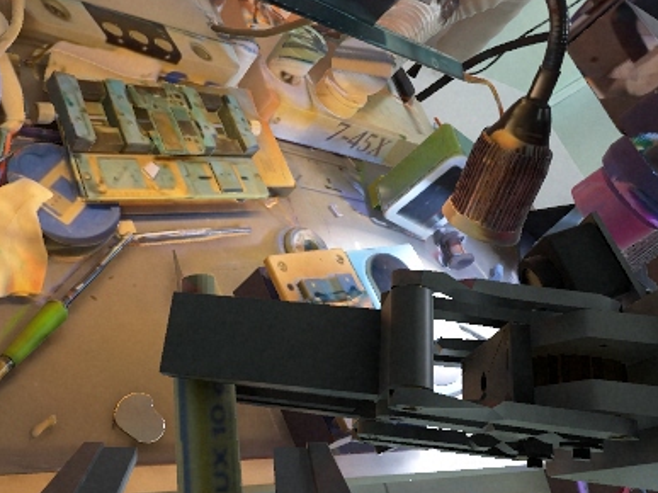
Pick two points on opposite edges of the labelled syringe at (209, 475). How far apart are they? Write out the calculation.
Physical size ≈ 1.8 cm
Opposite edges: (177, 477), (241, 475)
Size in the image = √((241 - 177)² + (477 - 475)²) = 64 px
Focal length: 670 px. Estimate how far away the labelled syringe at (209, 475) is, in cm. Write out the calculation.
Distance from the camera = focal length · physical size / size in the image = 670 · 1.8 / 64 = 18.8 cm
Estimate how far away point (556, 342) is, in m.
0.169
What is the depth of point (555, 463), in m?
0.221
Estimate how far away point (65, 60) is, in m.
0.485
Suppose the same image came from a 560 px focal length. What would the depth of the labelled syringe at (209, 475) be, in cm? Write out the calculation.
Distance from the camera = focal length · physical size / size in the image = 560 · 1.8 / 64 = 15.8 cm
